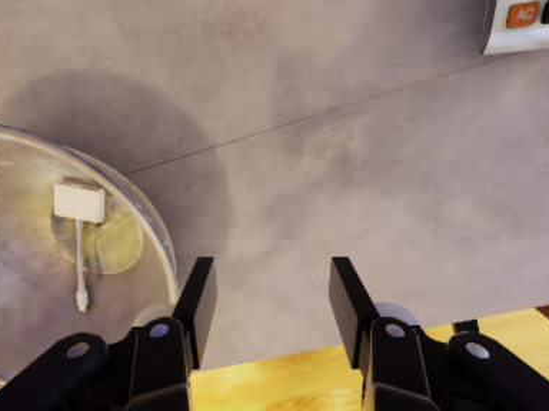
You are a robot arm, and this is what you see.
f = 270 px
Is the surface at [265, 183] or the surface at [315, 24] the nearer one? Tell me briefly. Pretty sure it's the surface at [315, 24].
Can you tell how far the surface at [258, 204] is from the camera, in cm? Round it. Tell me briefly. The depth is 23 cm.
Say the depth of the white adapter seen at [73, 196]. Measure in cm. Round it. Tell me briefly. Depth: 21 cm.
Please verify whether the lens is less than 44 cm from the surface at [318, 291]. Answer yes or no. Yes.
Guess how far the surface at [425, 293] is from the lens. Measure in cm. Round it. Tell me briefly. The surface at [425, 293] sits about 26 cm away.
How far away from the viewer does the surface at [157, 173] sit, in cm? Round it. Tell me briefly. About 22 cm from the camera.
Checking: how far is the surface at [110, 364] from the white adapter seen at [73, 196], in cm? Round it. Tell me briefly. 19 cm
